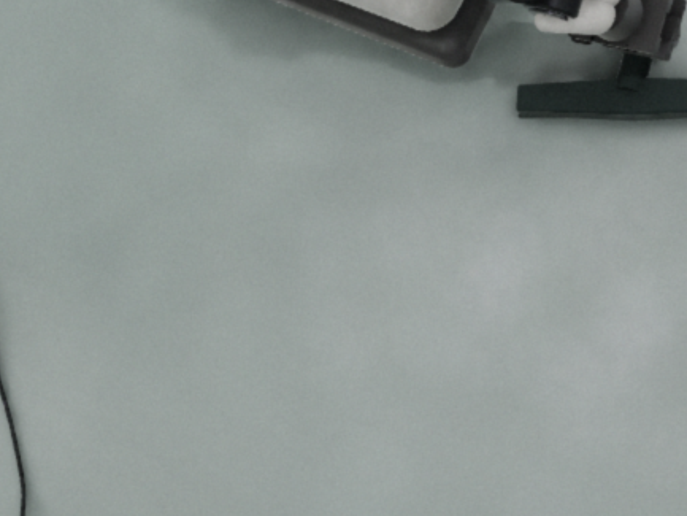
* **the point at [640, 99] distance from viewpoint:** 92.5 cm
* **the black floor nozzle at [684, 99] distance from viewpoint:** 90.8 cm
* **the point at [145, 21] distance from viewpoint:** 125.2 cm
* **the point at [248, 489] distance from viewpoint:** 106.1 cm
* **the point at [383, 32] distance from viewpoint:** 98.7 cm
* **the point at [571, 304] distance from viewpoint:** 94.9 cm
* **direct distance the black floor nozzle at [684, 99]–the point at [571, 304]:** 26.5 cm
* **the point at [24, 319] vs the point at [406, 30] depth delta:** 27.0 cm
